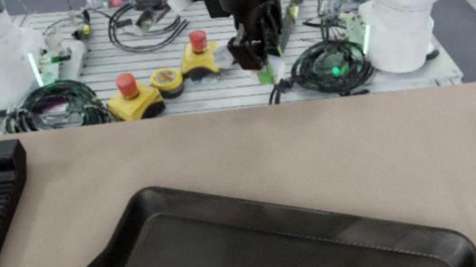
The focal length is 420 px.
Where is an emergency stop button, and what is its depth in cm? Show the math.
Location: (199, 58)
Edge pixels: (198, 30), (203, 83)
Size in pixels = √((203 - 198)² + (83 - 30)²) = 53 px
Actual size ≈ 11.5 cm
Depth = focal length × actual size / size in pixels = 420 × 11.5 / 53 = 91.1 cm
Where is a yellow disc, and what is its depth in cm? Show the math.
Location: (159, 79)
Edge pixels: (150, 83), (183, 83)
Size in pixels = 183 - 150 = 33 px
Actual size ≈ 6.6 cm
Depth = focal length × actual size / size in pixels = 420 × 6.6 / 33 = 84.0 cm
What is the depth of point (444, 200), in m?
0.52
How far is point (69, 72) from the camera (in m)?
0.92
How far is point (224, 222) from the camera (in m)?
0.50
